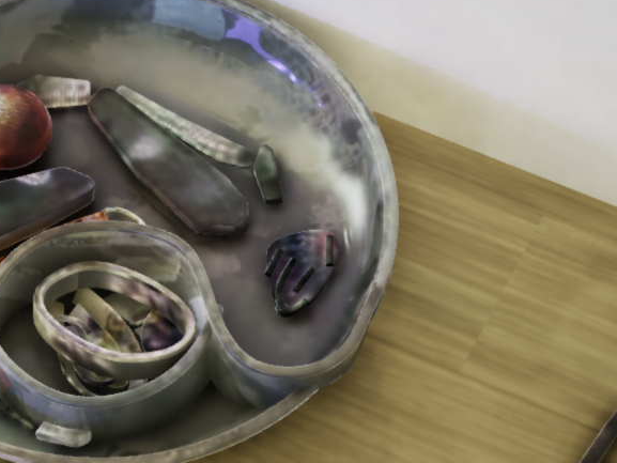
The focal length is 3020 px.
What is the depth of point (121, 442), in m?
1.379
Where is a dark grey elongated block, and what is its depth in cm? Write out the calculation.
Position in the image: (222, 205)
Edges: (146, 186), (184, 144)
Apparent span = sqrt((184 - 146)^2 + (186 - 144)^2) = 57 px
True span ≈ 2.8 cm
Distance = focal length * true span / apparent span = 3020 * 2.8 / 57 = 148.4 cm
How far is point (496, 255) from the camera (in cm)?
146.9
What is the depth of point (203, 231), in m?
1.461
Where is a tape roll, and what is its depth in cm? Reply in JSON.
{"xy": [174, 304], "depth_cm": 140.9}
